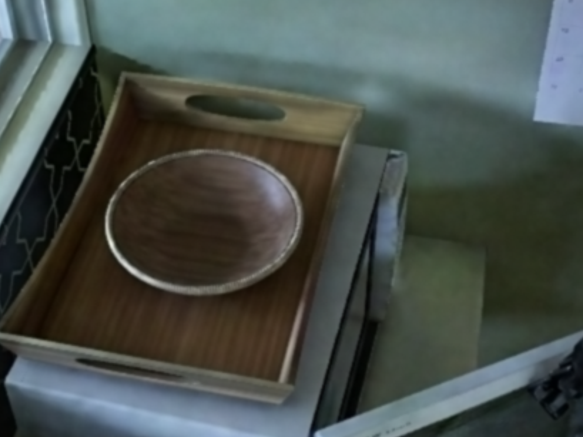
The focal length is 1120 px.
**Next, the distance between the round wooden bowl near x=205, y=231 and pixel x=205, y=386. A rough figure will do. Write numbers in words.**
twenty-six centimetres

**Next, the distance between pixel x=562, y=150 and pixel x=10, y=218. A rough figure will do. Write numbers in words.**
eighty-two centimetres

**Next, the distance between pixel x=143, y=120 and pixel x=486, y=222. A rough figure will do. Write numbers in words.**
sixty centimetres

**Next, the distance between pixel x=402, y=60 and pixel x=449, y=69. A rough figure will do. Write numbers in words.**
seven centimetres

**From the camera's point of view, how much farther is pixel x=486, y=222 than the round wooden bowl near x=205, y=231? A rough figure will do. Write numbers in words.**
thirty-eight centimetres

